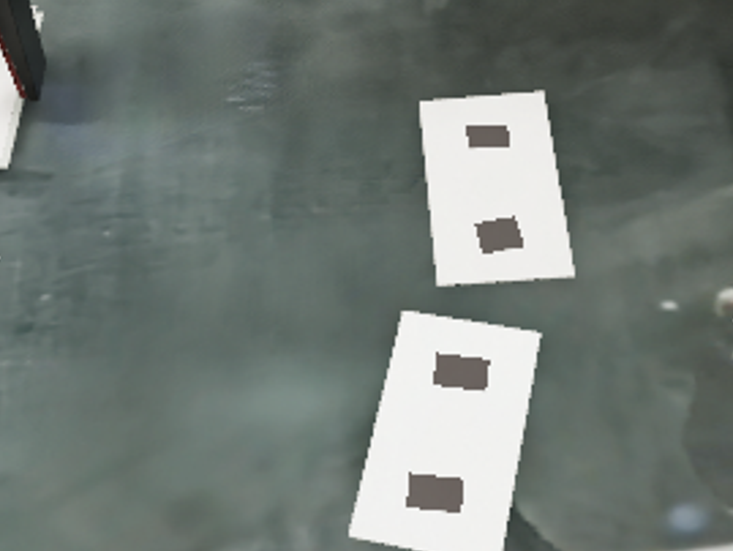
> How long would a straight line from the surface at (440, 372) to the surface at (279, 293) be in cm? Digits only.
7.0
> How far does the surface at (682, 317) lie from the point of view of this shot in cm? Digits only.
47.2
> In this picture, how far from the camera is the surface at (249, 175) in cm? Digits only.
51.7
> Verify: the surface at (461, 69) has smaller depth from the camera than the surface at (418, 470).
Nope
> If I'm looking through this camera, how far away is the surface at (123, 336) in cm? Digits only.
47.8
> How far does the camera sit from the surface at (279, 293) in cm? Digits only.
48.5
